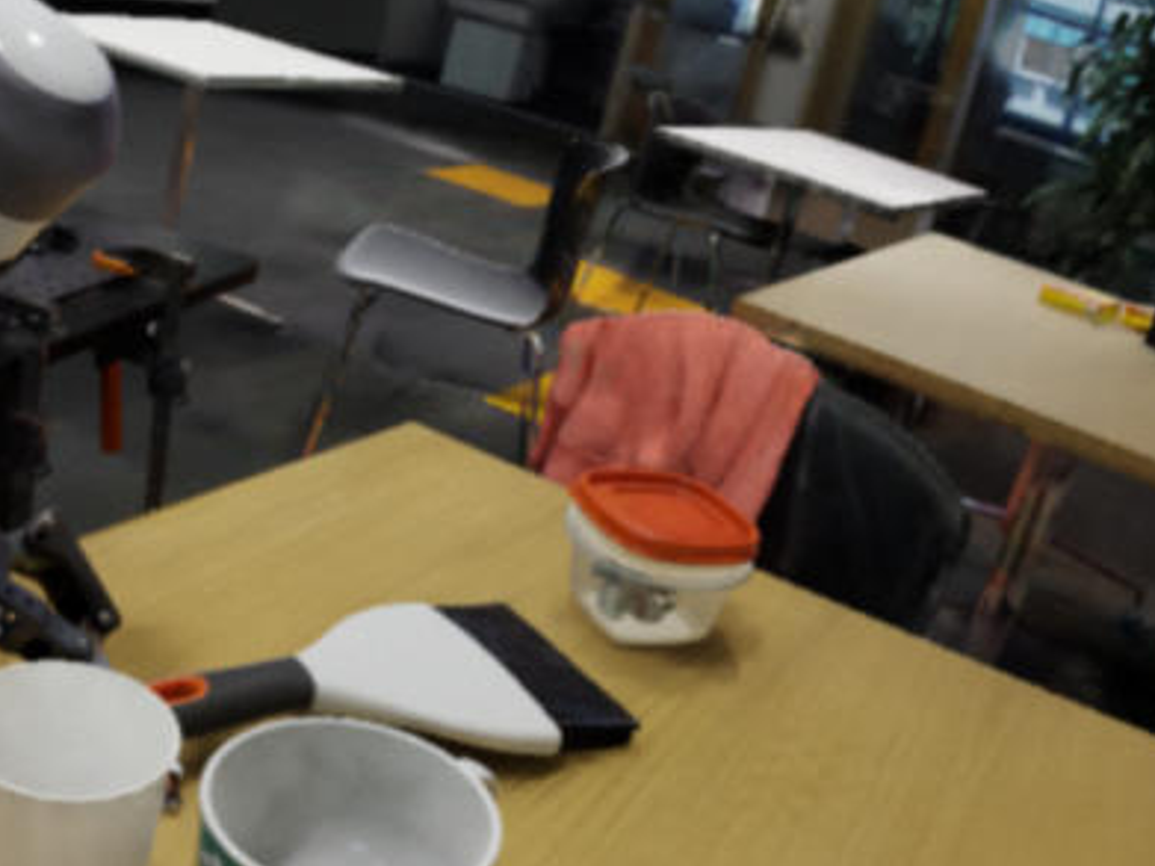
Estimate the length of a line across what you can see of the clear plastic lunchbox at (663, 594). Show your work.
Physical span ≈ 10.4 cm
Edge pixels: (570, 562), (717, 613)
Span in the image = √((717 − 570)² + (613 − 562)²) = 156 px
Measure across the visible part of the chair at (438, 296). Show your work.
Physical span ≈ 41.3 cm
Edge pixels: (334, 264), (534, 327)
Span in the image = √((534 − 334)² + (327 − 264)²) = 210 px
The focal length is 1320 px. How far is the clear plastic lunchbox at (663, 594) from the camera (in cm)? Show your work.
Depth = focal length × physical span ÷ span in the image = 1320 × 10.4 ÷ 156 = 88.0 cm
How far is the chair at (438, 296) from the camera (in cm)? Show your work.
Depth = focal length × physical span ÷ span in the image = 1320 × 41.3 ÷ 210 = 259.6 cm
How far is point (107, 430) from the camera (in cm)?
115.8
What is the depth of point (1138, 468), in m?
1.68
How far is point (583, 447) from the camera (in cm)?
129.6
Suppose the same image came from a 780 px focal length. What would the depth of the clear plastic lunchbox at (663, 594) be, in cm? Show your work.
Depth = focal length × physical span ÷ span in the image = 780 × 10.4 ÷ 156 = 52.0 cm
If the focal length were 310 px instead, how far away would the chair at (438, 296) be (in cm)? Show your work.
Depth = focal length × physical span ÷ span in the image = 310 × 41.3 ÷ 210 = 61.0 cm
